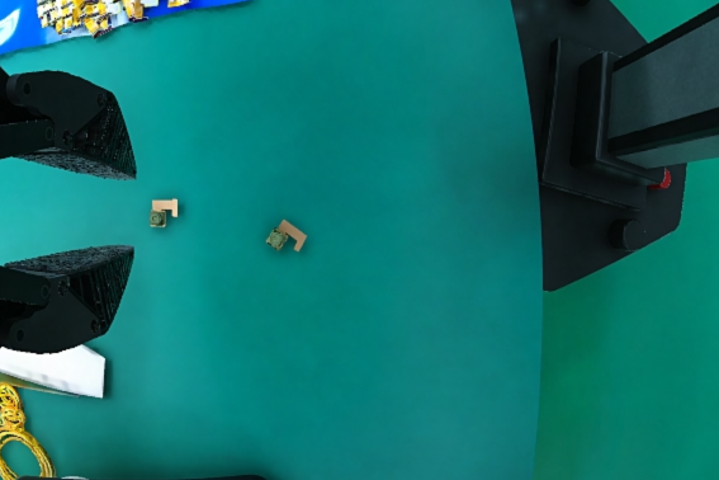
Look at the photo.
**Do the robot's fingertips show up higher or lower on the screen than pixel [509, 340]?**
In the shot, the robot's fingertips appear higher than pixel [509, 340].

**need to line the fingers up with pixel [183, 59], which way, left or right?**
Pretty sure it's right.

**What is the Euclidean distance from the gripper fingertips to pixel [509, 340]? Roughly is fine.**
8 in.

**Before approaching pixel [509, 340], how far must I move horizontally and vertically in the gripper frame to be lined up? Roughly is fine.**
Move 7 in right and 3 in down.

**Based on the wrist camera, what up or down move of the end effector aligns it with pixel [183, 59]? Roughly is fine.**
Shift 3 in up to line up.

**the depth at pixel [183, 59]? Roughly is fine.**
Looks like 9 in.

